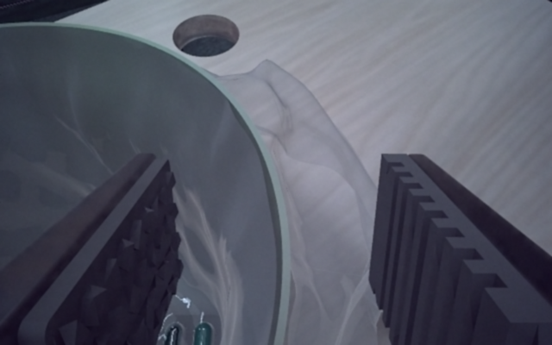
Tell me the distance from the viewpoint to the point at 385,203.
62 mm.
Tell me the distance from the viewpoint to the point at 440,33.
316 mm.
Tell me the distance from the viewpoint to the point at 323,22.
320 mm.
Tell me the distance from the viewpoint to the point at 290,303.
198 mm.
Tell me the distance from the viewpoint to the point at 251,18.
322 mm.
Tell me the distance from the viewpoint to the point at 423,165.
60 mm.
